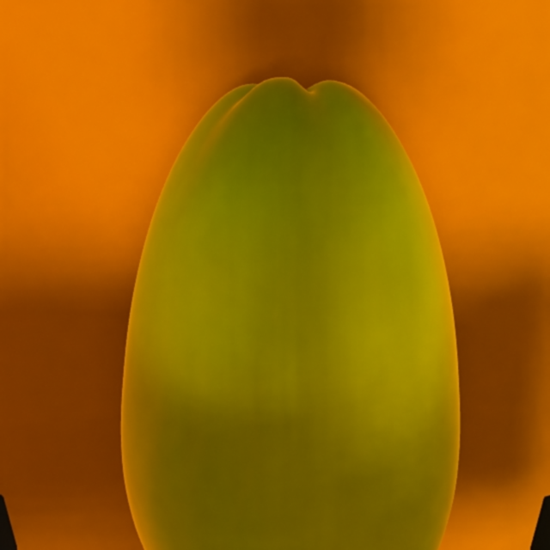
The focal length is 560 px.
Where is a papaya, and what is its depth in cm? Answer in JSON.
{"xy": [263, 375], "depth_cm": 7.7}
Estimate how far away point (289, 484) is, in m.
0.078
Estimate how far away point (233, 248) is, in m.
0.080
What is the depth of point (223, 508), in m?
0.080
